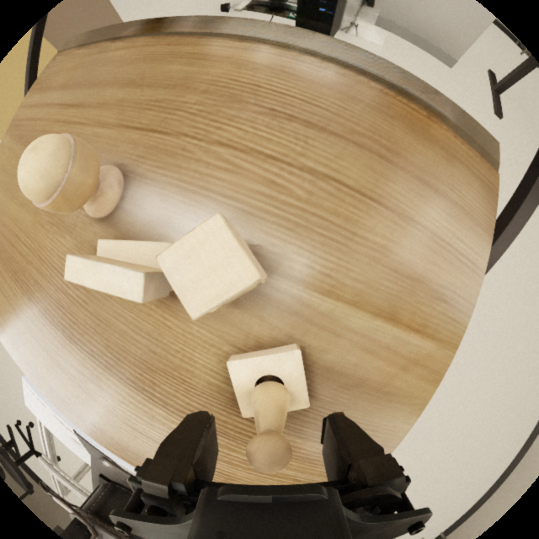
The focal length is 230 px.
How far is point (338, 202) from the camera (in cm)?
13.9
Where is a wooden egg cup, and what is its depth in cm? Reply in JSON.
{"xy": [104, 189], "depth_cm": 12.9}
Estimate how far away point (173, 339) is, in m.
0.14
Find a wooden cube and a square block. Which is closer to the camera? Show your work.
Wooden cube: pixel (221, 264), depth ~ 8.1 cm
Square block: pixel (259, 362), depth ~ 13.1 cm
Depths: 8.1 < 13.1
Closer to the camera: wooden cube
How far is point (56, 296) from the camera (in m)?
0.14
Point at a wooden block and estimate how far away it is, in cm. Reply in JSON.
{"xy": [117, 283], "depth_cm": 9.8}
